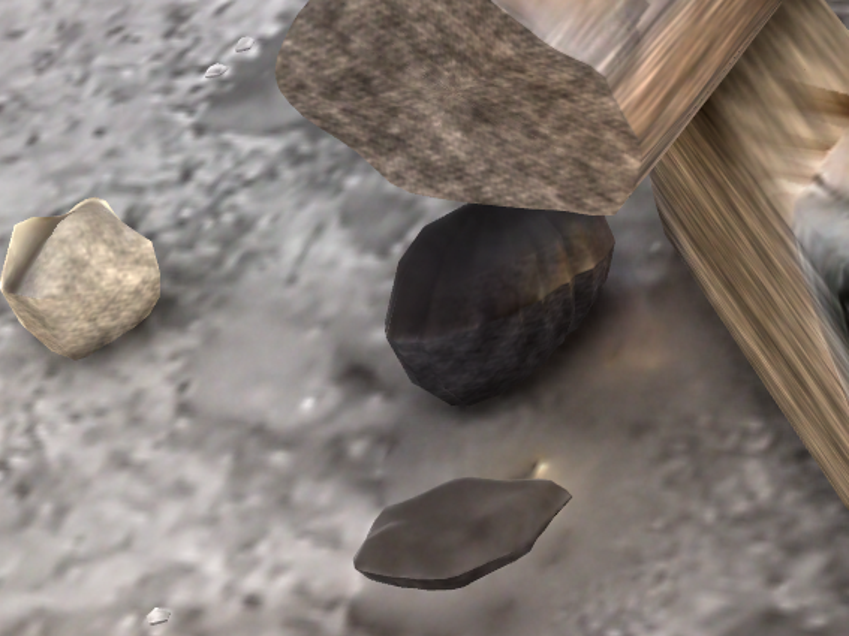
Q1. What's the minimum gripper opening that fits around the small beige chunk at pixel (66, 259), in centimeters? Digits only.
A1. 3.9

Q2. Length of the straight line joining the small beige chunk at pixel (66, 259) and the dark oval stone at pixel (541, 273), in centimeters? Digits only.
A2. 12.8

